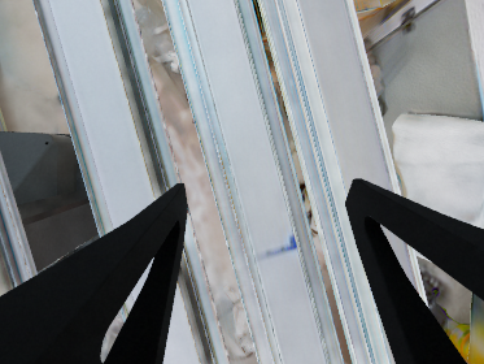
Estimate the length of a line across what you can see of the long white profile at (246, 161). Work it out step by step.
Real size ~ 8.5 cm
Endpoints: (207, 171), (290, 150)
Size in pixels = sqrt((290 - 207)**2 + (171 - 150)**2) = 86 px
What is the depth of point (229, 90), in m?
0.213
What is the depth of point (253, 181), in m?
0.216
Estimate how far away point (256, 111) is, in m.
0.216
